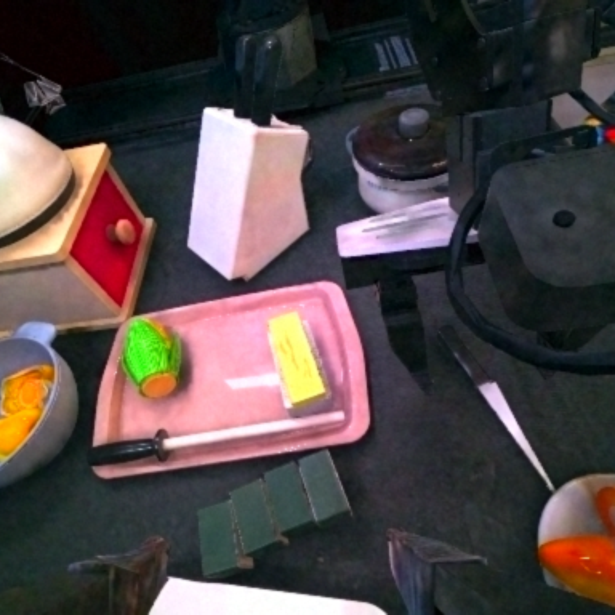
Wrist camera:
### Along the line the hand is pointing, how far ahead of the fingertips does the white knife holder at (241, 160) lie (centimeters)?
20.6 cm.

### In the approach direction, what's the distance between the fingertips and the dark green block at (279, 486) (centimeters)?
12.0 cm.

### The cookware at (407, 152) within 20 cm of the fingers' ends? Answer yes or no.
No.

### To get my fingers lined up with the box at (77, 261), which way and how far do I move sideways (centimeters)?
17.9 cm left.

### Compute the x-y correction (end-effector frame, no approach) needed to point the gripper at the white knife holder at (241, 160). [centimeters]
3.8 cm left and 18.1 cm up.

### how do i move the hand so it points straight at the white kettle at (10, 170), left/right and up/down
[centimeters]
20.6 cm left and 16.6 cm up.

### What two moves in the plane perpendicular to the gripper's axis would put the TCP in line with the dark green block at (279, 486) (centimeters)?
0.4 cm left and 4.4 cm down.

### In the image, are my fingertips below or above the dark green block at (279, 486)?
Below.

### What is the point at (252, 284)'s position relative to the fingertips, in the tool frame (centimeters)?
3.6 cm left, 8.2 cm up and 27.6 cm forward.

